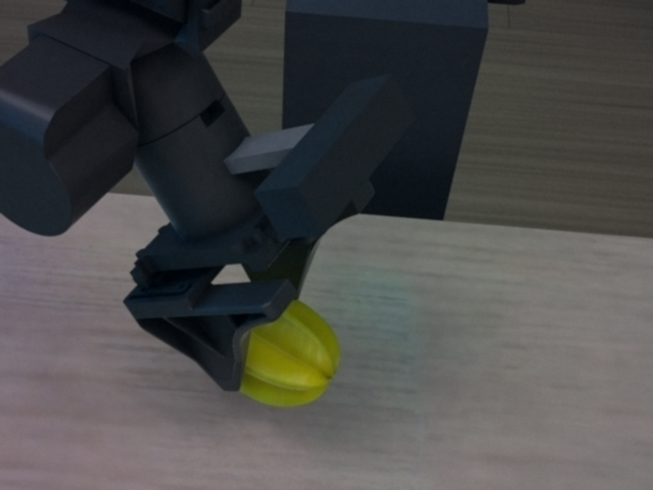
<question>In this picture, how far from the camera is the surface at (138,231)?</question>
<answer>That's 72.8 cm.</answer>
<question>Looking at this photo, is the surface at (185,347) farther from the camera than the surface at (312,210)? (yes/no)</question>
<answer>Yes</answer>
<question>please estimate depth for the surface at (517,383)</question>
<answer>It's about 67.2 cm away.</answer>
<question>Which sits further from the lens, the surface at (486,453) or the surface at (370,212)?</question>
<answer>Probably the surface at (370,212).</answer>
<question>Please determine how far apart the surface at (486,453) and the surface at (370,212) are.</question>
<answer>Close to 28.9 cm.</answer>
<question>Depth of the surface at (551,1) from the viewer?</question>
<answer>Estimated at 204.7 cm.</answer>
